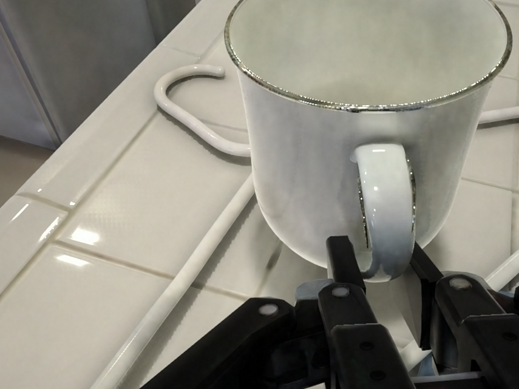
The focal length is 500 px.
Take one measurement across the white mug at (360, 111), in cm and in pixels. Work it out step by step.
True span ≈ 8.0 cm
Opposite edges: (233, 63), (468, 152)
Span in the image = √((468 − 233)² + (152 − 63)²) = 251 px
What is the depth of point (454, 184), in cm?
18.1
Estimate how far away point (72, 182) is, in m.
0.279
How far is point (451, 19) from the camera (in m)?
0.183
